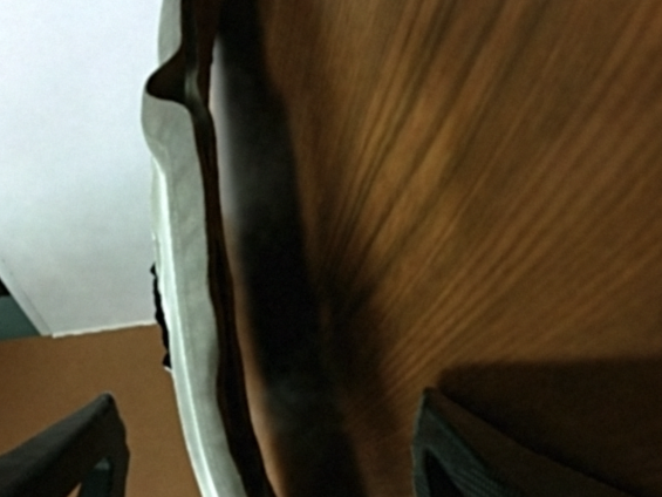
The grey clothes at (222, 438) sits 4 cm from the gripper's fingertips.
The point at (220, 167) sits 35 cm from the gripper's fingertips.
The point at (285, 134) sits 13 cm from the gripper's fingertips.
The point at (185, 138) sits 9 cm from the gripper's fingertips.
